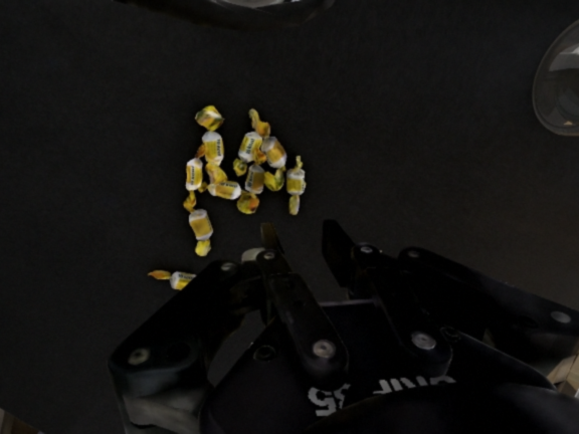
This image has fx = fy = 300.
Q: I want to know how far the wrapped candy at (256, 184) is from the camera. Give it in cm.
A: Around 23.9cm
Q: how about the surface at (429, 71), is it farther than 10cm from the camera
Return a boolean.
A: True
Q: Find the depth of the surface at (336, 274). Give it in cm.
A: Around 15.1cm
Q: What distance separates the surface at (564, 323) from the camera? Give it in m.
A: Around 0.090m
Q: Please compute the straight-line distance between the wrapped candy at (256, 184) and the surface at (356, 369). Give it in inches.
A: Around 7.1in
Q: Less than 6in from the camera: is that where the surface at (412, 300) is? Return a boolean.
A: True
